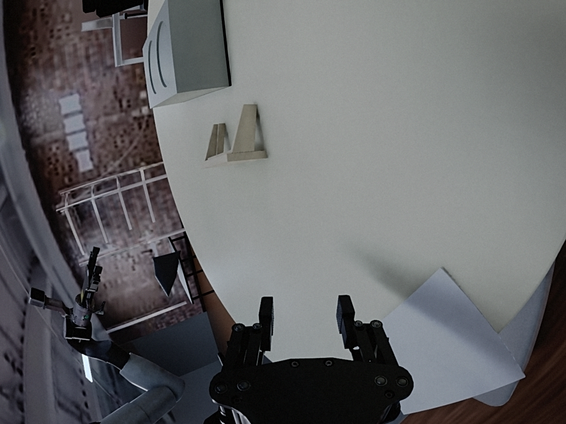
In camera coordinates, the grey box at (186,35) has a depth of 266 millimeters.
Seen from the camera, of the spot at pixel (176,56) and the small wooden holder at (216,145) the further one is the small wooden holder at (216,145).
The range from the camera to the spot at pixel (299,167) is 249 millimeters.
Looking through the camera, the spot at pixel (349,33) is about 156 millimeters away.
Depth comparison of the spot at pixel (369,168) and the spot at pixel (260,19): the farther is the spot at pixel (260,19).
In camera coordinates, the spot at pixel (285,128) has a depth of 248 millimeters.
